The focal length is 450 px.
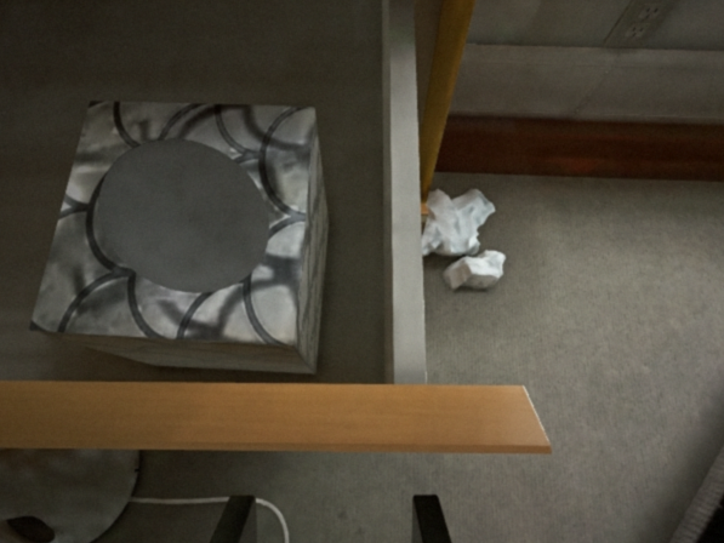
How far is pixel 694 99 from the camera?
95.8 cm

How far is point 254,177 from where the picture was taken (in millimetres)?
201

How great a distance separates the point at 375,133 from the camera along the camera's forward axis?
35.3 centimetres

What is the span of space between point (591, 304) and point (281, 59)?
0.760 meters

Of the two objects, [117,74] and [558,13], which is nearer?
[117,74]

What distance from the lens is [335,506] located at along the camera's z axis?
76.0cm

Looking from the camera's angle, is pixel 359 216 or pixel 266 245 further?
pixel 359 216

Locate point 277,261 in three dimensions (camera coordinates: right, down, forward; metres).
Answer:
(-0.036, -0.004, 0.190)

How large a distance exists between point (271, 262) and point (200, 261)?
3.2cm

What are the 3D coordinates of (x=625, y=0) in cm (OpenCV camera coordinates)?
(42.7, -44.0, 74.4)

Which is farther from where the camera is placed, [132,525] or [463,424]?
[132,525]

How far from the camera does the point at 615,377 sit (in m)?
0.840

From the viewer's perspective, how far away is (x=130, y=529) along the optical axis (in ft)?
2.431

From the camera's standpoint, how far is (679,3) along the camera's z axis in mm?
746

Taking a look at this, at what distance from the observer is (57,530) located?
65.3 centimetres

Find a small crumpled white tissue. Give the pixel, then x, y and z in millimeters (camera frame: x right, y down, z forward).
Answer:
(474,274), at (208, 5, 839)

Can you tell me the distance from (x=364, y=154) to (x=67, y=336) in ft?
0.769

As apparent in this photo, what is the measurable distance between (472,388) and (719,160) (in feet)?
3.859
